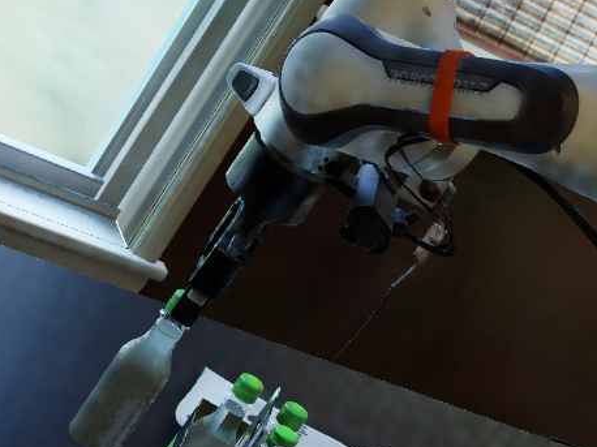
Based on this photo, what's the distance between pixel 309,107 and the bottle located at 140,387?
A: 0.19 m
B: 0.37 m
-> B: 0.37 m
Based on this photo, what's the distance between pixel 433,306 and pixel 226,188?
A: 0.45 m
B: 0.23 m
-> A: 0.45 m
Based on this photo, what's the distance between pixel 518,385 and pixel 106,302?
A: 1.26 m
B: 0.56 m
C: 1.89 m
D: 0.84 m
-> A: 1.26 m
Based on this photo, what's the distance between pixel 438,188 and pixel 136,163?
A: 0.46 m
B: 0.70 m
-> A: 0.46 m
The bottle located at 140,387 and pixel 136,163: which of them is farther from the lens?
A: pixel 136,163
B: the bottle located at 140,387
-> A: pixel 136,163
Which one is less deep in the scene, pixel 433,306 or pixel 309,107?
A: pixel 309,107
B: pixel 433,306
-> A: pixel 309,107
Let me know the depth of pixel 226,188.
A: 5.14 m
B: 2.87 m
-> B: 2.87 m
